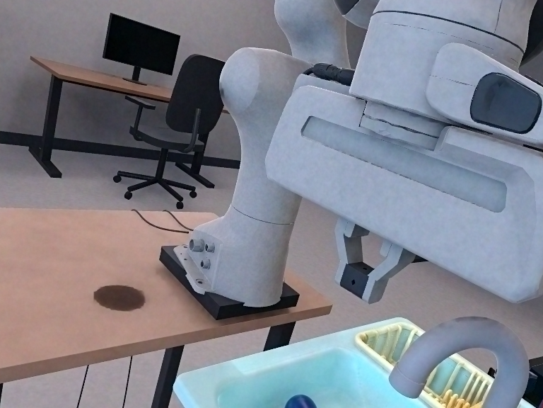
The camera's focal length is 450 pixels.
1. how far away is point (507, 84) from the yellow dish rack at (452, 402)
Answer in centimeters. Round it. Just the number.
44
2. which is nearer, the yellow dish rack at (452, 402) or the grey faucet spout at (512, 385)
grey faucet spout
3. depth of point (162, 375)
Answer in centimeters. Round it. Just the number.
128
4. Depth of point (384, 196) from the viewer? Answer in centimeters. Round it. Just the number.
26
